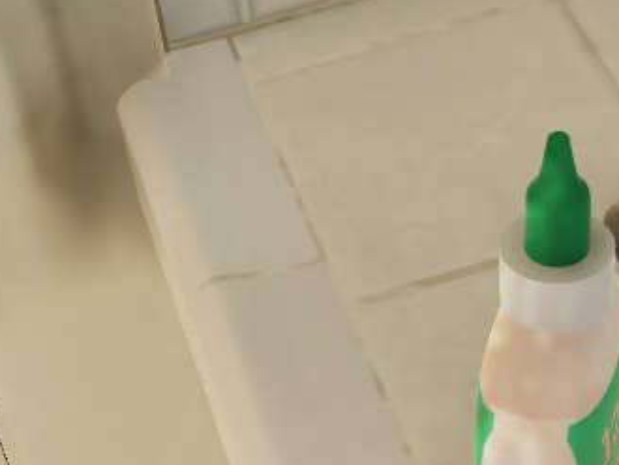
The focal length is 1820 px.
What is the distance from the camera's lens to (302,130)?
0.592m

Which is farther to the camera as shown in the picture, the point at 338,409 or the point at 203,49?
the point at 203,49

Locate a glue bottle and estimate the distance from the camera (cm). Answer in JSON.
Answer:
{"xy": [552, 419], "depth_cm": 38.6}

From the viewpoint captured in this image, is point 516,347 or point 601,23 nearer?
point 516,347

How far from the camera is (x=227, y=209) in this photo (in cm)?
56.8

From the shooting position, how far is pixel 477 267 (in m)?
0.541

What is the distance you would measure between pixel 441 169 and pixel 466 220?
0.024m

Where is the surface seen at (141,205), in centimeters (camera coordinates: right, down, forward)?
(-5.9, -1.0, 64.1)

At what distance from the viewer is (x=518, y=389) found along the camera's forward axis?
38.9cm

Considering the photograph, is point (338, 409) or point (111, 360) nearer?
point (338, 409)

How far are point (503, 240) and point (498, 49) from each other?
233 mm

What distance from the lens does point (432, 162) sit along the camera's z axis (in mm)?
575

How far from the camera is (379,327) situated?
1.730 feet

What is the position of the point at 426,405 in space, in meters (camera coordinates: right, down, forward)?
(0.033, 0.048, 0.505)

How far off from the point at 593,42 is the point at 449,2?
54 mm

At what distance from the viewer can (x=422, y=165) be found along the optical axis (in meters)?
0.574

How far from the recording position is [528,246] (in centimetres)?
38.0
